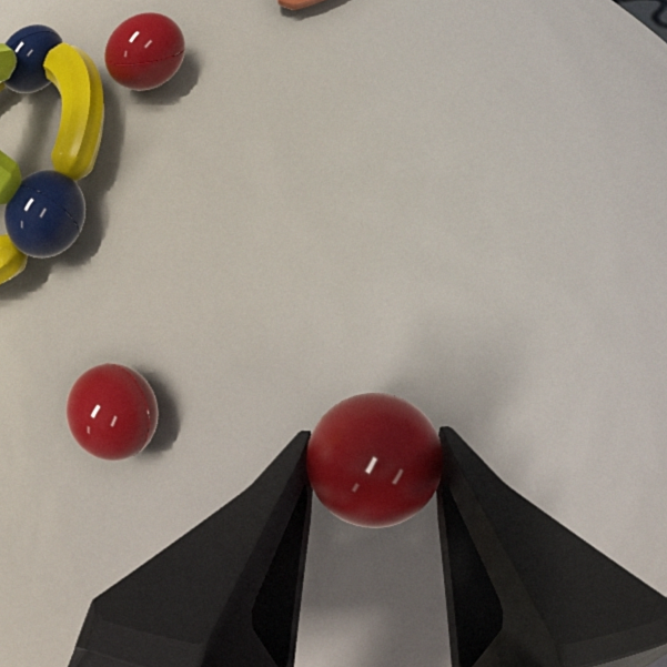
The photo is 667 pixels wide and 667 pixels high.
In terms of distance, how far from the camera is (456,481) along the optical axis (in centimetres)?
8.3

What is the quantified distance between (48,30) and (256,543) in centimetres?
22.4

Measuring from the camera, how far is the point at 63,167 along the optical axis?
0.131m

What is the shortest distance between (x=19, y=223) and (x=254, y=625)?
0.493ft

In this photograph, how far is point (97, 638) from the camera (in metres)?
0.037

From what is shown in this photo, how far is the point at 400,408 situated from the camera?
9.7 centimetres

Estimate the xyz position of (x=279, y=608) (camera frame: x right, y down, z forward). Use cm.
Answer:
(-1.4, 6.5, 8.4)

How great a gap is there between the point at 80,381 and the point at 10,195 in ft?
0.247

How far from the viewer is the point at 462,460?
84 millimetres

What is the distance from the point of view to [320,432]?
0.322 feet

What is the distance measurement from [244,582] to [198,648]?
0.016m

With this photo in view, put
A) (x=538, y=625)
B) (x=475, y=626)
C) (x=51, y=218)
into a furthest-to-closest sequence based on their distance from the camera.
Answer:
(x=51, y=218), (x=475, y=626), (x=538, y=625)

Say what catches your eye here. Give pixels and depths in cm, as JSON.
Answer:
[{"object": "red ball", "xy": [376, 471], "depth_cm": 8.7}]

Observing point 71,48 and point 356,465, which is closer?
point 356,465

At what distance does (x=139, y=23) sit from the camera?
0.122m

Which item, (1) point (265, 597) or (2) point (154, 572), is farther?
(1) point (265, 597)

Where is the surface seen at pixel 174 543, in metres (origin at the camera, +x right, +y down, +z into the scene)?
(-0.026, 0.033, 0.059)

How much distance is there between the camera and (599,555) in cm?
4.7
